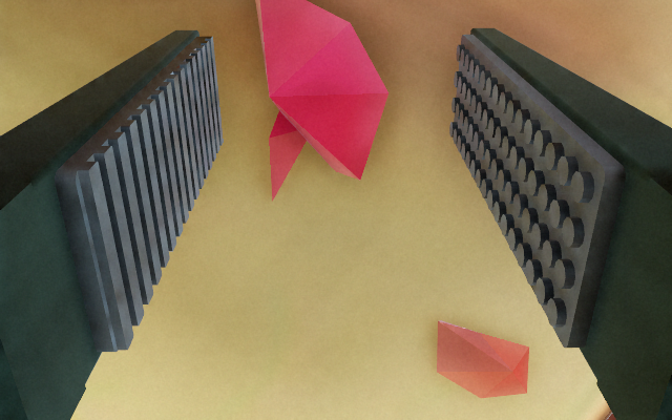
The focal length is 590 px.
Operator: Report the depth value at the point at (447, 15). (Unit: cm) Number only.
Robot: 12.9
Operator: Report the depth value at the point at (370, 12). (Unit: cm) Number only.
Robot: 12.8
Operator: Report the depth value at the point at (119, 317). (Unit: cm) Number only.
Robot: 6.3
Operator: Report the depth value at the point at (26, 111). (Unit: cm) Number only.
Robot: 13.4
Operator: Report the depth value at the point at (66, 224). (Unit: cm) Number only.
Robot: 5.6
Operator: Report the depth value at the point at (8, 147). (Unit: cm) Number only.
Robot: 5.8
